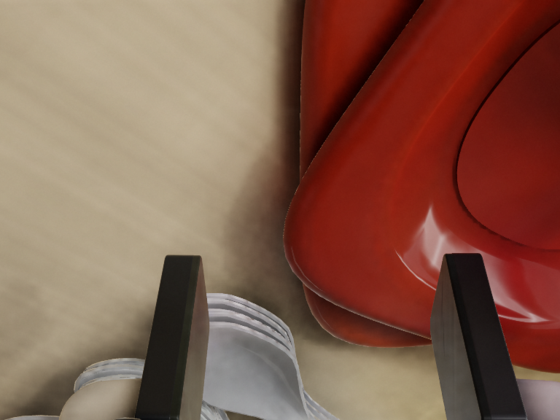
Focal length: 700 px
> How far does the camera sit from the spot at pixel <297, 255> in cm? No need to be exact.
18
> distance from camera to the spot at pixel <307, 321> in cm? No need to be exact.
22
> Estimate the real-world distance between the spot at pixel <167, 235> and the spot at pixel <307, 321>. I need it in cm. No need to be exact.
6
> Let me know the depth of the spot at pixel <167, 235>. I need it in cm. No need to be exact.
19
> Is it the spot at pixel <160, 5> or the spot at pixel <293, 389> that's farther from the camera?
spot at pixel <293, 389>
